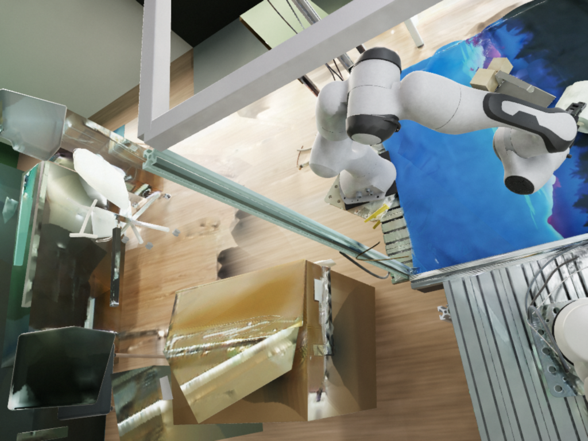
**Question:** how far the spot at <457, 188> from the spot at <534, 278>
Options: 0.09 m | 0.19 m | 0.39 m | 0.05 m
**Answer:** 0.39 m

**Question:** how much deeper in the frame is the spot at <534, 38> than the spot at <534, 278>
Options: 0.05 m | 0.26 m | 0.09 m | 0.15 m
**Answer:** 0.26 m

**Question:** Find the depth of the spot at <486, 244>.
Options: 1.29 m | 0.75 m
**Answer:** 1.29 m

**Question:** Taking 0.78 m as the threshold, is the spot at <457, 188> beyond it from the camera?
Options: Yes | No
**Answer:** Yes

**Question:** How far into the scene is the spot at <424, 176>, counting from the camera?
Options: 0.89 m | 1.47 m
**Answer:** 1.47 m

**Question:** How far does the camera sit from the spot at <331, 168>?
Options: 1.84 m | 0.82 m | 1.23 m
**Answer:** 1.23 m

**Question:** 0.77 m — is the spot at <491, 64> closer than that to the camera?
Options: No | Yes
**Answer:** No

